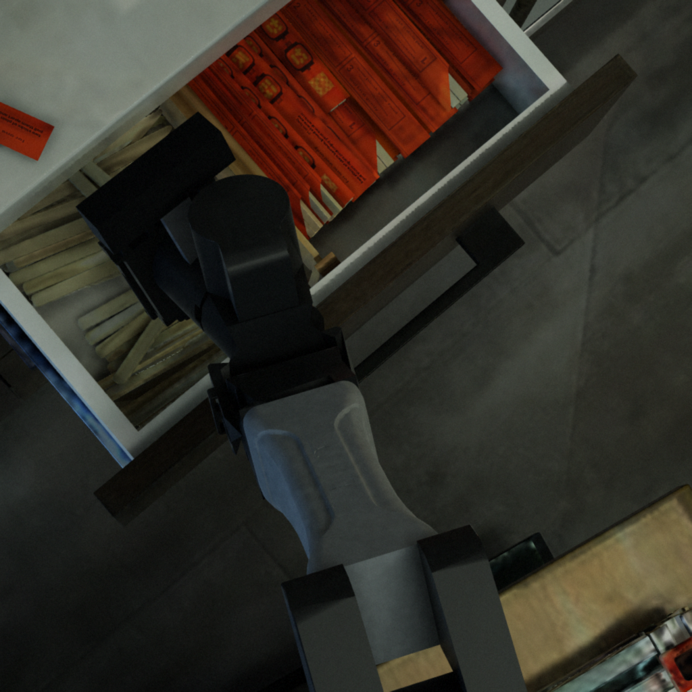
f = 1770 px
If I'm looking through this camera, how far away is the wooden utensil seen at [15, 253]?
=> about 3.9ft
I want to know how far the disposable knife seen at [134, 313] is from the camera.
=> about 4.0ft
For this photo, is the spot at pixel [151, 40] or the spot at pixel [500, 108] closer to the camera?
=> the spot at pixel [151, 40]
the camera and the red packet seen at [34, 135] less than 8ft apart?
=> yes
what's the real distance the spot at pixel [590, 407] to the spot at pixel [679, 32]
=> about 1.5ft
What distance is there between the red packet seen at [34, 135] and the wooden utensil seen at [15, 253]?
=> about 0.5ft
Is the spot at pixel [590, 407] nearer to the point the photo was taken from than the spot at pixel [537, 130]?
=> no
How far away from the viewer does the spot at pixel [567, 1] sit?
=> about 6.1ft
